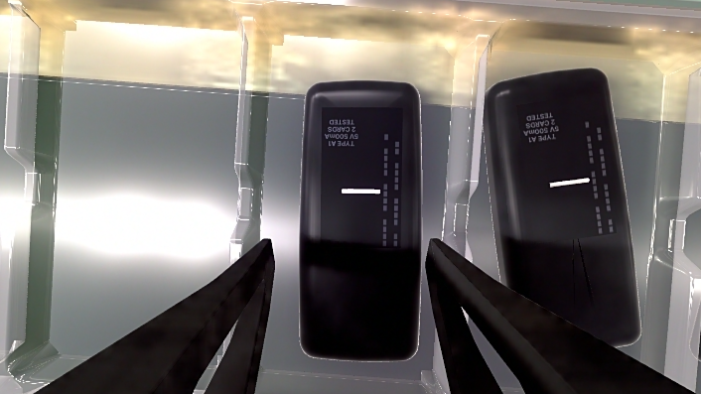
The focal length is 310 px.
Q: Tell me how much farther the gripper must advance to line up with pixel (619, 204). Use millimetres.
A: 8 millimetres or so.
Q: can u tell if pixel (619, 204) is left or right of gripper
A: Pretty sure it's right.
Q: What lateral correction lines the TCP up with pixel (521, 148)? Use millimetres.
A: That's 64 millimetres to the right.
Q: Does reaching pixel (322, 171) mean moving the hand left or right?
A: It's left for pixel (322, 171).
